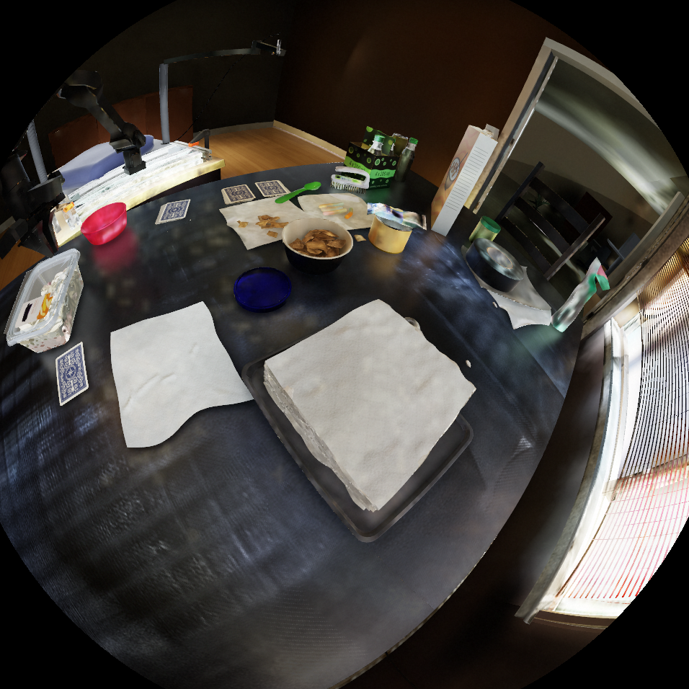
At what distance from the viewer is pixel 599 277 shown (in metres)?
0.415

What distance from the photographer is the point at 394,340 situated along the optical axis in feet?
0.945

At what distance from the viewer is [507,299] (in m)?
0.542

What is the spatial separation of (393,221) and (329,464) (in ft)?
1.479

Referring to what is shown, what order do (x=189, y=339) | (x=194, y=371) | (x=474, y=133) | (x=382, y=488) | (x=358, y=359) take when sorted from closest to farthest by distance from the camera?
(x=382, y=488), (x=358, y=359), (x=194, y=371), (x=189, y=339), (x=474, y=133)

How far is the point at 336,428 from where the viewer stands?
21.8cm

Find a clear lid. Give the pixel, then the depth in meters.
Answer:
(58, 269), 0.243 meters

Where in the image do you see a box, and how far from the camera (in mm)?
(451, 202), 543 mm

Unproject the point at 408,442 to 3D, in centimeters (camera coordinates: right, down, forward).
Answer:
(5.8, 9.0, 22.6)

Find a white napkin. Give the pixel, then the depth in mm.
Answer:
(163,390), 273 mm

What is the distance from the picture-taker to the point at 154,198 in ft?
1.859

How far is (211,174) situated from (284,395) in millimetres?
860

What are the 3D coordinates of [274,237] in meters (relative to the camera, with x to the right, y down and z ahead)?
(-0.132, -0.202, 0.462)

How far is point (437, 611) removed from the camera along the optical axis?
59.0cm

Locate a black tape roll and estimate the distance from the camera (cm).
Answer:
[483, 251], 54.7 cm

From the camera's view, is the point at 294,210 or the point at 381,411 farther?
the point at 294,210

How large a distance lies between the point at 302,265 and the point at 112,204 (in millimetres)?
512

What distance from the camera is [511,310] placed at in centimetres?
51.7

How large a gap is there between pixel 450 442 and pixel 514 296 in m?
0.454

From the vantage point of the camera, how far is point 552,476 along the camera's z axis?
820mm

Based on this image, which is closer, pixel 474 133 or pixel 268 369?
pixel 268 369
